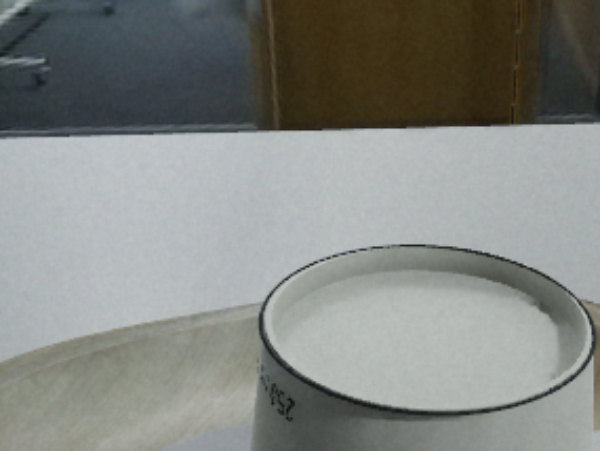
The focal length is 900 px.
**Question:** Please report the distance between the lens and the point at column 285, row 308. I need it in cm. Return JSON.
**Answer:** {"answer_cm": 14.9}

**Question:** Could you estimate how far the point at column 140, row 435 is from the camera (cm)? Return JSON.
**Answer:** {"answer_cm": 27.0}

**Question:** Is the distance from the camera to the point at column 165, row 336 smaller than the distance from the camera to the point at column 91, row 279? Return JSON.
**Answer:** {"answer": true}

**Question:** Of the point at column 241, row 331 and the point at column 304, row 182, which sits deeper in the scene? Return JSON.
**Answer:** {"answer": "point at column 304, row 182"}

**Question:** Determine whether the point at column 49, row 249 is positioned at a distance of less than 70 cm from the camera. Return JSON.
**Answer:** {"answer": true}

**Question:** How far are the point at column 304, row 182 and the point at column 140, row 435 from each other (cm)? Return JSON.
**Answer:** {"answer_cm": 32.5}

